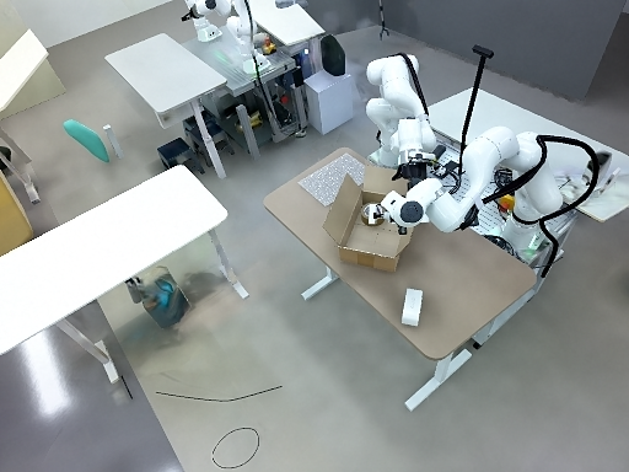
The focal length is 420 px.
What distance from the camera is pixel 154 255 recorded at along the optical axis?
6.759 ft

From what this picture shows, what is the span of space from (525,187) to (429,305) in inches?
23.38

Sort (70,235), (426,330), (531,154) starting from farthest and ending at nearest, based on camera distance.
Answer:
(70,235) → (426,330) → (531,154)

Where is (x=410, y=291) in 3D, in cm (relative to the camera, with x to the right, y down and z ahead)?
(37.7, 21.8, 165.0)

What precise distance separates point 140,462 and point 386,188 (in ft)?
6.36

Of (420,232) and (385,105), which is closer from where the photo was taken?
(420,232)

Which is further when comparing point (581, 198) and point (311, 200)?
point (311, 200)

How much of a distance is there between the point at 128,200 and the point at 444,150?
179.4cm

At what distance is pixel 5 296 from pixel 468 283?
6.926 feet

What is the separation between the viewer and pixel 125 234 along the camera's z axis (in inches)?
85.57

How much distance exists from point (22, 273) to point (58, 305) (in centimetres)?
33.3

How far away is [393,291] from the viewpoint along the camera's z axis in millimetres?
1739

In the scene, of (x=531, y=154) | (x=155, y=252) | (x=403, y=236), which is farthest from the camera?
(x=155, y=252)

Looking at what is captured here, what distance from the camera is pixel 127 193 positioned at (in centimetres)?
237.8

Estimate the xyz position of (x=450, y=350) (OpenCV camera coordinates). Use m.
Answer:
(0.499, 0.423, 1.553)

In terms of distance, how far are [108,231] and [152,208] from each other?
0.819 ft

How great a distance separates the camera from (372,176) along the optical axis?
1.95 metres

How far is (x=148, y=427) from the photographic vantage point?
93.80 inches

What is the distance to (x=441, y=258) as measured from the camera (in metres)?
1.82

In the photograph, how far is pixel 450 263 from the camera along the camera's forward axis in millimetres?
1797

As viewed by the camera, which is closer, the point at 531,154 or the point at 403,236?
the point at 531,154

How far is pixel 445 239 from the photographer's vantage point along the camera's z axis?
74.14 inches

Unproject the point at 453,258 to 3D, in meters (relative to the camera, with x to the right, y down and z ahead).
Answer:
(0.598, 0.097, 1.811)
